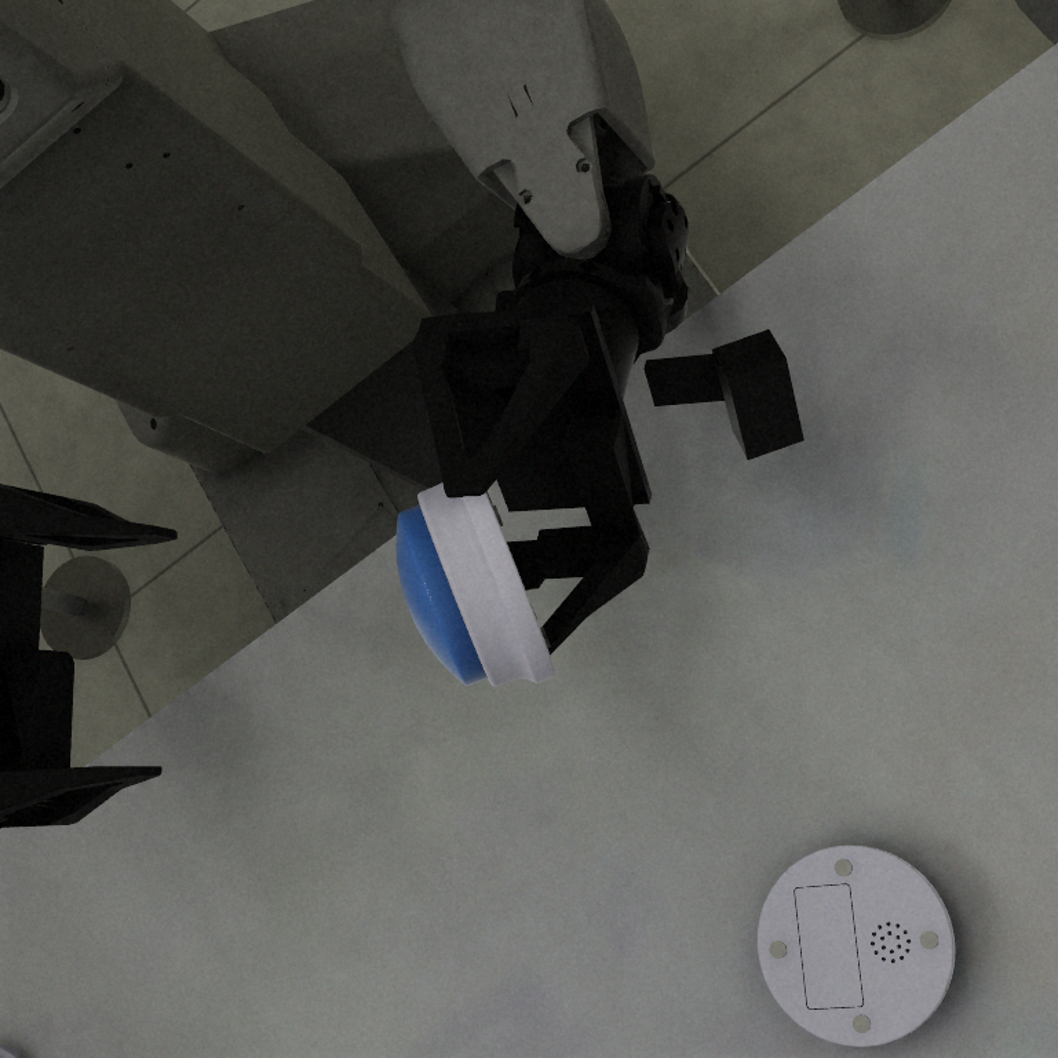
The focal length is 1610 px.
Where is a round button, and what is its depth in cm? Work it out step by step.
Location: (853, 940)
Edge pixels: (856, 845), (856, 1046)
Apparent size = 1046 − 845 = 201 px
Physical size ≈ 8.7 cm
Depth = focal length × physical size ÷ apparent size = 1610 × 8.7 ÷ 201 = 69.7 cm
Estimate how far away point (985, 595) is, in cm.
77.3
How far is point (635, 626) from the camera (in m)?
0.835
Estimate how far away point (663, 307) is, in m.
0.708
